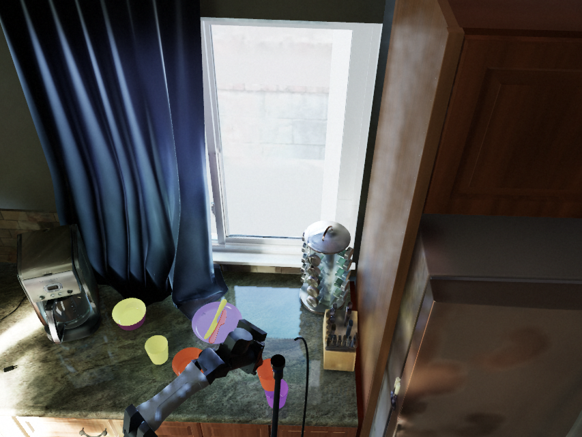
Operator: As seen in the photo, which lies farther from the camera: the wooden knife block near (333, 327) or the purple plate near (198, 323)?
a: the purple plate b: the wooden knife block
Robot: a
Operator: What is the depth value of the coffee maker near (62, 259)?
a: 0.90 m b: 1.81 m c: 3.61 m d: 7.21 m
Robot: b
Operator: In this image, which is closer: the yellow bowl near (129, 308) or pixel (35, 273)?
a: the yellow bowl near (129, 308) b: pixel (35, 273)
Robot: b
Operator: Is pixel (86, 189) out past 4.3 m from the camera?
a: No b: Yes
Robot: a
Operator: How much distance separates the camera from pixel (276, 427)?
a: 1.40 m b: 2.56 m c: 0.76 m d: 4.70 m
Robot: a
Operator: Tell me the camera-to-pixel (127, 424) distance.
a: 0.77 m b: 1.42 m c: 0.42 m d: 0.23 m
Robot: b
